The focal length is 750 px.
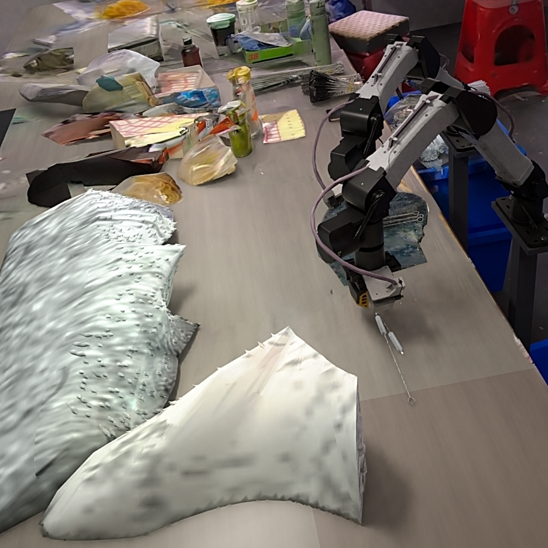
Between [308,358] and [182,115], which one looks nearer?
[308,358]

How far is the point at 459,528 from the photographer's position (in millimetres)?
1067

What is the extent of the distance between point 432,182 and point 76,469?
143.5 centimetres

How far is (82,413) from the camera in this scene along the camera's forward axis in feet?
4.108

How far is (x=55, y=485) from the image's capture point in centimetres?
119.8

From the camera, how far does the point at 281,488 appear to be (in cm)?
114.8

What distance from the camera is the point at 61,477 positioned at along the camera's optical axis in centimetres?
119.9

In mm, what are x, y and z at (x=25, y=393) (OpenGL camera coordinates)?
(-442, -212, -1335)

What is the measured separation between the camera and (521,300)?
1.735 metres

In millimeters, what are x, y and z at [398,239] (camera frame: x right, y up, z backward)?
(276, 77, -1670)

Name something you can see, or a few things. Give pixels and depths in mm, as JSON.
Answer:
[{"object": "cream plastic bag", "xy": [211, 158], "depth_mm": 1992}]

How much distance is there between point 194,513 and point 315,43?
71.39 inches

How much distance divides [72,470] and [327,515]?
0.415 m

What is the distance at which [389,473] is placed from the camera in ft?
3.810

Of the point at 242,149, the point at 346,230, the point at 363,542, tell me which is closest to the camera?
the point at 363,542

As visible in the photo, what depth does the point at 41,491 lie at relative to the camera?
3.895ft

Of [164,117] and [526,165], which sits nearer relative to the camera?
[526,165]

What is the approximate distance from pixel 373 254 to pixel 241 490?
487 mm
